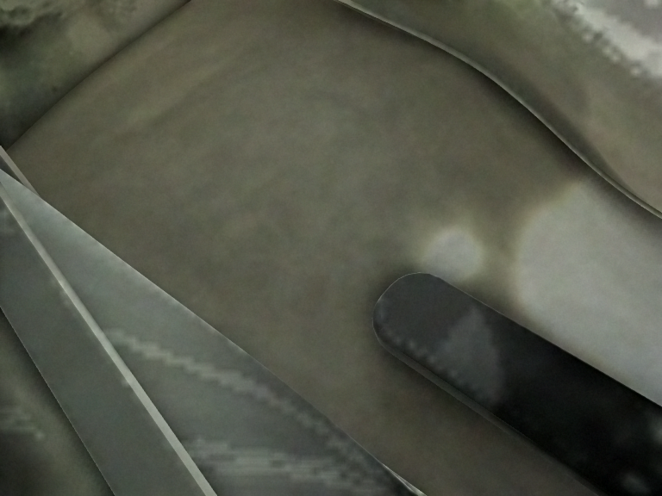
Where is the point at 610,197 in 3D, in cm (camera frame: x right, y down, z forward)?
(11.9, -2.1, 29.1)

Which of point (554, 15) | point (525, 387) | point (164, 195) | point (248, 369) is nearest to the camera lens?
point (248, 369)

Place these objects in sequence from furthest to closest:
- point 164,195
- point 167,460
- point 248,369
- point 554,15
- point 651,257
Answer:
point 164,195
point 651,257
point 554,15
point 248,369
point 167,460

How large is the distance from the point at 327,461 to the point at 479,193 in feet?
0.530

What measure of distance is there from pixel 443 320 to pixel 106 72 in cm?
26.0

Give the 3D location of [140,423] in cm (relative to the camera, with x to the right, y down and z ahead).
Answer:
(-3.4, 3.1, 12.1)

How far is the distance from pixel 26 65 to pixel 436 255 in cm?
25.1

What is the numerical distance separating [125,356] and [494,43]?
0.692ft

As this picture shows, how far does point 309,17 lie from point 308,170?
0.358 ft

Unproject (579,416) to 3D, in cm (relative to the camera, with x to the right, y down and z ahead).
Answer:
(7.9, 5.4, 21.8)

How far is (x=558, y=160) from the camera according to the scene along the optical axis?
29.7 cm

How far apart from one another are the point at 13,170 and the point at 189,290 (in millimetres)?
86

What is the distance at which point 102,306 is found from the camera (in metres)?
0.167

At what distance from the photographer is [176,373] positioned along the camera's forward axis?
0.527 ft

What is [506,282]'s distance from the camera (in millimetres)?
274

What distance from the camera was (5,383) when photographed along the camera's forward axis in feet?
0.430

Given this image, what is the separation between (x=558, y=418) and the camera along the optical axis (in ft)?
0.719

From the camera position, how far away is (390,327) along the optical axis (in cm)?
25.1

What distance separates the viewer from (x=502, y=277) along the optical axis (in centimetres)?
27.5

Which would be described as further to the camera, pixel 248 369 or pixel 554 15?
pixel 554 15

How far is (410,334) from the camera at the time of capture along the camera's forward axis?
248mm

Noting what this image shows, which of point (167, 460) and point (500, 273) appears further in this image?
point (500, 273)

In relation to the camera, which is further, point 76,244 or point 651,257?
point 651,257
